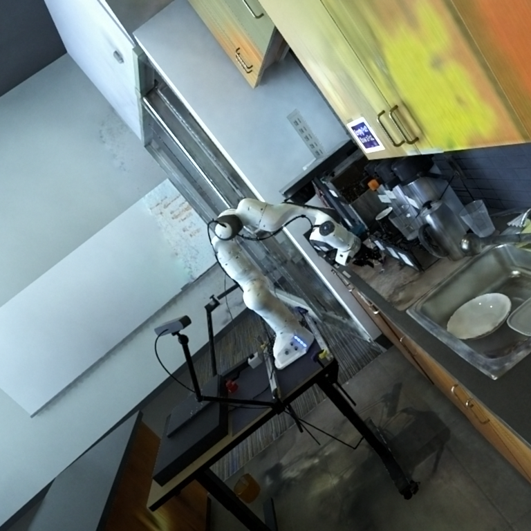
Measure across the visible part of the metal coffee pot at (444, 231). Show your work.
Actual size: about 15.2 cm
Endpoints: (424, 246), (459, 221)
Size in the image = sqrt((459 - 424)^2 + (246 - 221)^2) = 43 px
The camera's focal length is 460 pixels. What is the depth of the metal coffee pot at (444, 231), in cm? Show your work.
Distance from the camera = focal length * actual size / size in the image = 460 * 15.2 / 43 = 162.6 cm
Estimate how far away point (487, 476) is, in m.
1.89
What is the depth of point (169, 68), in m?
2.59
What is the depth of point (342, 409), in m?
2.17
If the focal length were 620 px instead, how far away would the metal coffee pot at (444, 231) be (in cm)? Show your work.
Distance from the camera = focal length * actual size / size in the image = 620 * 15.2 / 43 = 219.2 cm
